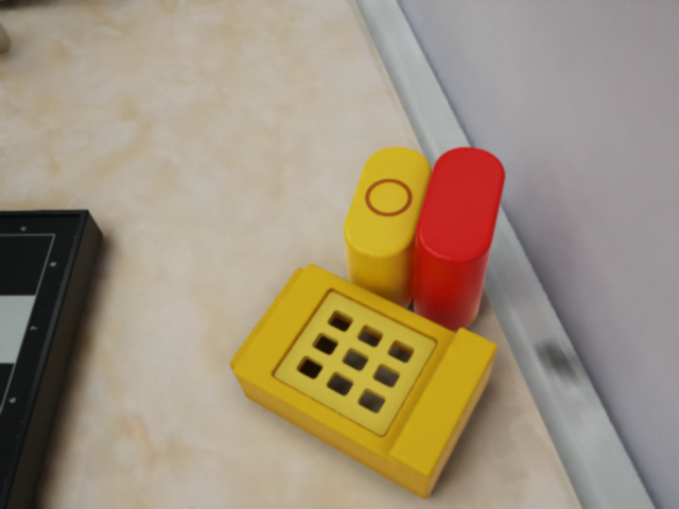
In camera coordinates, the red toy brick near (442, 263) has a depth of 0.291m.
In camera coordinates, the spot at (544, 298) has a depth of 0.367m.
In camera coordinates, the spot at (437, 212) has a depth of 0.301m.
In camera coordinates, the spot at (333, 76) has a depth of 0.445m.
In camera coordinates, the spot at (324, 142) has a depth of 0.415m.
